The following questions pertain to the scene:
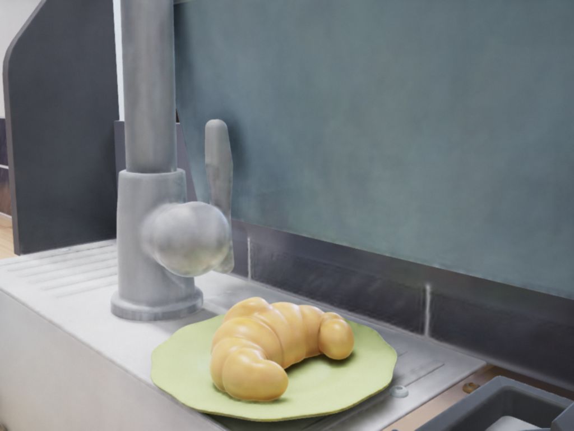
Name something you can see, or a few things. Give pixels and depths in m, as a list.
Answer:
- croissant (284,337): 0.227 m
- faucet (176,246): 0.268 m

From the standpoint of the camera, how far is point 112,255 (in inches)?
16.75

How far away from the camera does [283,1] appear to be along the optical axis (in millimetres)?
246

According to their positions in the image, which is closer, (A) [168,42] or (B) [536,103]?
(B) [536,103]

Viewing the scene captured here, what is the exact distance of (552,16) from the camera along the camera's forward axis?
17.2 cm

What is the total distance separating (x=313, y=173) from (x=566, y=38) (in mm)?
121

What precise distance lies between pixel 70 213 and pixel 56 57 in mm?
115

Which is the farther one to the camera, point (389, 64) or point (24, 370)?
point (24, 370)

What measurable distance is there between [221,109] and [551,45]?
16.7cm

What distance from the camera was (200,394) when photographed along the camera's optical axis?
0.681 feet

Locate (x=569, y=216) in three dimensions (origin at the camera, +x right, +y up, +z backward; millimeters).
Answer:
(90, 0, -188)

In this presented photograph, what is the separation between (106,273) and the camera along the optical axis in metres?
0.378

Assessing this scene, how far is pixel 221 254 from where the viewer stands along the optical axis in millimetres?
280

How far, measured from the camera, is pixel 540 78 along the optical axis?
18.1cm

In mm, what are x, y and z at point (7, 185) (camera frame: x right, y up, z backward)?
(-265, 28, -559)

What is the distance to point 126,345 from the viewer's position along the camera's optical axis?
0.269 metres

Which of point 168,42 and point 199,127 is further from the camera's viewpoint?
point 199,127

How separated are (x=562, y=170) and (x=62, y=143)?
359 millimetres
